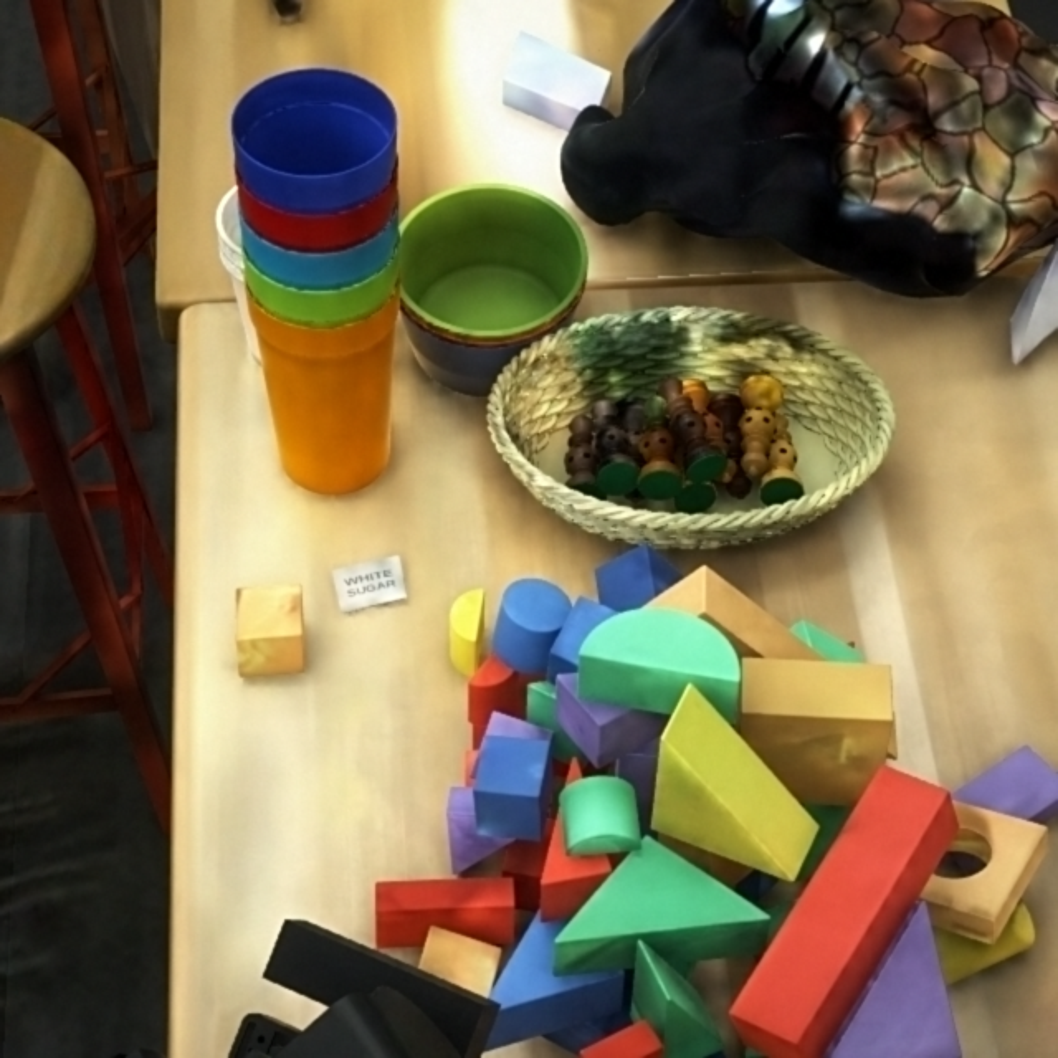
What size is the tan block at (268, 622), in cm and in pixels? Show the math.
Actual size ≈ 5.0 cm
Edges: (266, 585), (272, 674)
Size in the image = √((272 − 266)² + (674 − 585)²) = 89 px
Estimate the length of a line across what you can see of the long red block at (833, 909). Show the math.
Actual size ≈ 5.1 cm
Edges: (803, 891), (890, 944)
Size in the image = √((890 − 803)² + (944 − 891)²) = 102 px
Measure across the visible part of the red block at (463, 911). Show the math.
Actual size ≈ 7.1 cm
Edges: (375, 915), (513, 909)
Size in the image = √((513 − 375)² + (915 − 909)²) = 138 px
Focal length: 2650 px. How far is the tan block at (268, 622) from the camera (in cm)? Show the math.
Depth = focal length × actual size / size in the image = 2650 × 5.0 / 89 = 148.9 cm
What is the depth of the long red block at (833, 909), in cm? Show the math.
Depth = focal length × actual size / size in the image = 2650 × 5.1 / 102 = 132.5 cm
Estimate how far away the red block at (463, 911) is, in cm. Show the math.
Depth = focal length × actual size / size in the image = 2650 × 7.1 / 138 = 136.3 cm
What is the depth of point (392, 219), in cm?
144.9
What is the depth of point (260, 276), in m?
1.46
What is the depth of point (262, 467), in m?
1.60
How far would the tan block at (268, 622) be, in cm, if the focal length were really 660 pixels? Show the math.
Depth = focal length × actual size / size in the image = 660 × 5.0 / 89 = 37.1 cm
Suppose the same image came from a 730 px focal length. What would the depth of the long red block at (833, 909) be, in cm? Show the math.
Depth = focal length × actual size / size in the image = 730 × 5.1 / 102 = 36.5 cm
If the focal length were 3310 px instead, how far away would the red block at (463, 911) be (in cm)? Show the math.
Depth = focal length × actual size / size in the image = 3310 × 7.1 / 138 = 170.3 cm
